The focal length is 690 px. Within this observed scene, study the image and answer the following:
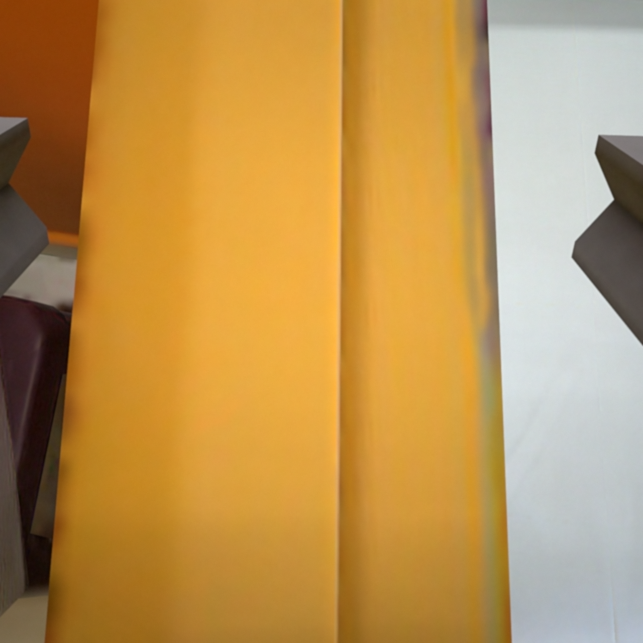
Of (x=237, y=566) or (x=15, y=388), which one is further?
(x=15, y=388)

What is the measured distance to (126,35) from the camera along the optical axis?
0.104m

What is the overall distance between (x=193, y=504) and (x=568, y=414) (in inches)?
7.75

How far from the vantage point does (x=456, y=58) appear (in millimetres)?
119

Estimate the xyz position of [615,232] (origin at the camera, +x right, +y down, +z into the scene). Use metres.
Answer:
(0.042, -0.013, 0.099)

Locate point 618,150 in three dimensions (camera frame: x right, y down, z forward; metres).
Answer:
(0.040, -0.023, 0.092)

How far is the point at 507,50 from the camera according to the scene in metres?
0.283

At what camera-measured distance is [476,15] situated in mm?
121

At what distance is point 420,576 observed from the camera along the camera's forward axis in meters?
0.102

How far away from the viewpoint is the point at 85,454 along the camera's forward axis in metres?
0.092

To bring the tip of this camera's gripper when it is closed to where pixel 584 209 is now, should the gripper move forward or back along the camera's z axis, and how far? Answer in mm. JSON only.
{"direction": "forward", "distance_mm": 153}

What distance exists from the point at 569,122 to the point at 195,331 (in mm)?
232

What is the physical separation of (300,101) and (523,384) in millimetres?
182

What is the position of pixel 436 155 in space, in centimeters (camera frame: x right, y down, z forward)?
(1.9, -2.8, 11.6)

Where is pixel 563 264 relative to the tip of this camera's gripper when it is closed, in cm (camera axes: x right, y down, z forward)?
(9.5, 0.5, 14.9)

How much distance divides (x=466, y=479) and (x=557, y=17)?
0.814 ft

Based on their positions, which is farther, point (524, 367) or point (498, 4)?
point (498, 4)

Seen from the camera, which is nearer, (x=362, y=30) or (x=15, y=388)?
(x=362, y=30)

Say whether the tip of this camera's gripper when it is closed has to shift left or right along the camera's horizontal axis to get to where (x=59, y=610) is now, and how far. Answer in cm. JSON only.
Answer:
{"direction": "left", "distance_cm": 3.2}

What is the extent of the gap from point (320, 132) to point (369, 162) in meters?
0.016

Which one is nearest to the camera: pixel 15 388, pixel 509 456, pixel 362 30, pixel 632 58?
pixel 362 30

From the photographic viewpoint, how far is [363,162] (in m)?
0.115

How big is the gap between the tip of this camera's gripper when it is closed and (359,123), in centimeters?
1.0

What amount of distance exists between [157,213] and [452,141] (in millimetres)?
51

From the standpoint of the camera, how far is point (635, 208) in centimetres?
9.4

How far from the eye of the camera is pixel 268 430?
0.093 meters

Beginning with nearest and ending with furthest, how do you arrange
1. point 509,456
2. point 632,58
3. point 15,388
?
point 509,456, point 632,58, point 15,388
